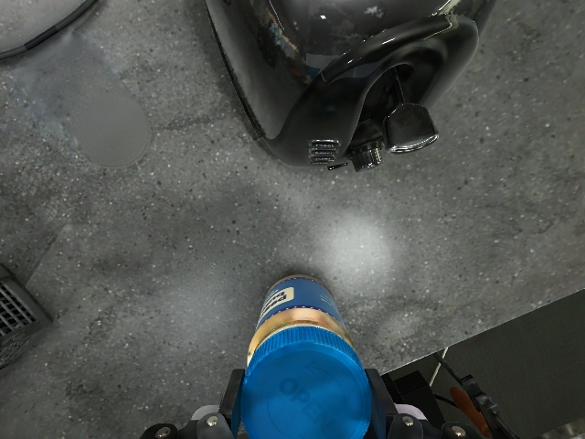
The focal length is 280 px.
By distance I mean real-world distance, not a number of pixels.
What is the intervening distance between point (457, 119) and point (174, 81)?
0.944ft

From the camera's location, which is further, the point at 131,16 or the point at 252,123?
the point at 131,16

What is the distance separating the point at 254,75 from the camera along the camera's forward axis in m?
0.145

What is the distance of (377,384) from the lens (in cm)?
14.7

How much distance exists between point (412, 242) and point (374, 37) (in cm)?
22.0

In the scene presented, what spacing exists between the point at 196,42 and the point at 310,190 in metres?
0.185

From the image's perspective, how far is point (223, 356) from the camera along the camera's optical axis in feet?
0.967

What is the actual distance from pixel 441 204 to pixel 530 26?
0.639 feet

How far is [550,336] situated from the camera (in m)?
1.276

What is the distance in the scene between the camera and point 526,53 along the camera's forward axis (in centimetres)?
27.8

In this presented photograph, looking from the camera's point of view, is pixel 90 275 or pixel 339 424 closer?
pixel 339 424

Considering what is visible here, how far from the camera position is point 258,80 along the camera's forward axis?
145 mm

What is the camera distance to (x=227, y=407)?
0.131m

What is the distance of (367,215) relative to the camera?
0.287 m

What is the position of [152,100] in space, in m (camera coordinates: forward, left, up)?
(0.281, 0.141, 0.120)

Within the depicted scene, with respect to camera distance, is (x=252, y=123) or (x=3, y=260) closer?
(x=252, y=123)

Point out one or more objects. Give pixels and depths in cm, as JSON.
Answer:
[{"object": "robot mounting table", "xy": [476, 401], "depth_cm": 35.5}]

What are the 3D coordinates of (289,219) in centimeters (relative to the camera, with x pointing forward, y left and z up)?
(28.7, 0.3, 0.0)
